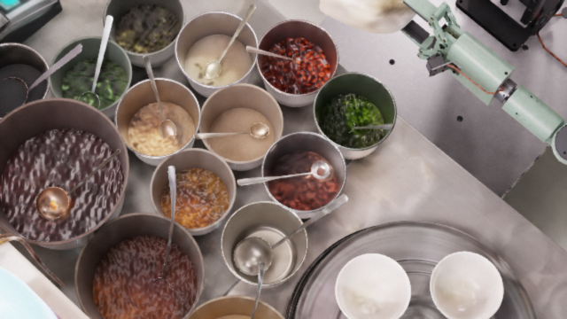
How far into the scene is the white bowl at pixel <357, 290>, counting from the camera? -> Roughly 1.75 meters.
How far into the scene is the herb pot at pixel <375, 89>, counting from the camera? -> Roughly 1.82 meters.
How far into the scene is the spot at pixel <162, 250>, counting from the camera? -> Roughly 1.78 meters.
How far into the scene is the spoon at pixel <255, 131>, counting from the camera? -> Roughly 1.85 meters.
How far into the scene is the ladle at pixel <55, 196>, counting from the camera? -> Roughly 1.78 meters.
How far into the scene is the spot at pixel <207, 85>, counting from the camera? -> Roughly 1.79 meters.
